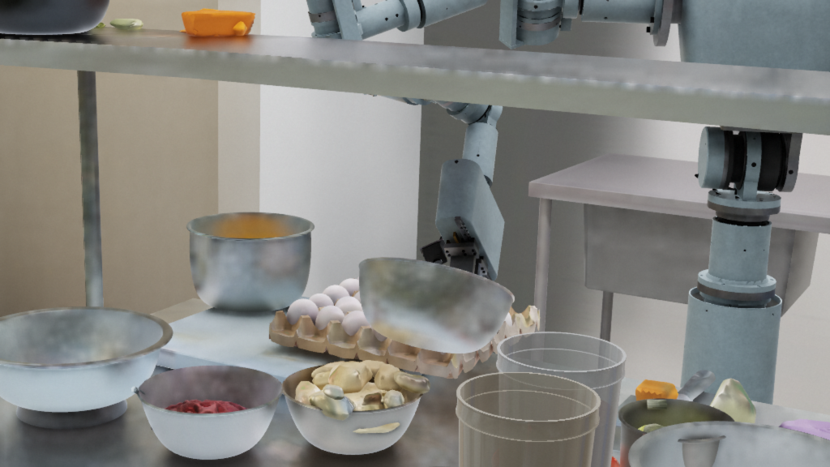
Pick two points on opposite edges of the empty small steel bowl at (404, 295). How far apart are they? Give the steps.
Real size ≈ 16.3 cm
Opposite edges: (359, 288), (502, 324)
Size in the image = √((502 - 359)² + (324 - 288)²) = 147 px
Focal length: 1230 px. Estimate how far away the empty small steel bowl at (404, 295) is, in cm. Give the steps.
Depth = focal length × real size / size in the image = 1230 × 16.3 / 147 = 136.4 cm
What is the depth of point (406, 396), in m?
1.525
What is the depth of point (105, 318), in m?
1.656
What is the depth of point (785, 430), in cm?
131.1
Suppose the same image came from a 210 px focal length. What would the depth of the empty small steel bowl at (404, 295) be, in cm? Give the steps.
Depth = focal length × real size / size in the image = 210 × 16.3 / 147 = 23.3 cm
